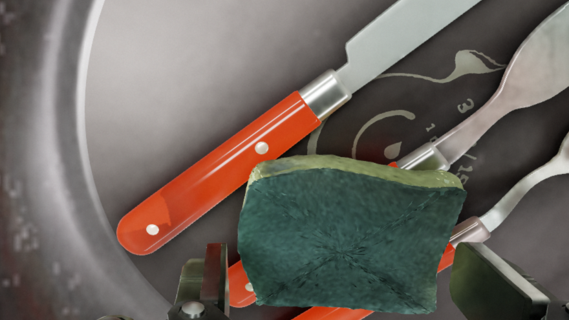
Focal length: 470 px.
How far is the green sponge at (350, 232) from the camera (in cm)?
14.6
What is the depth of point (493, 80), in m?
0.16
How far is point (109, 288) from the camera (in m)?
0.19
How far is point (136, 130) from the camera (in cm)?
16.7
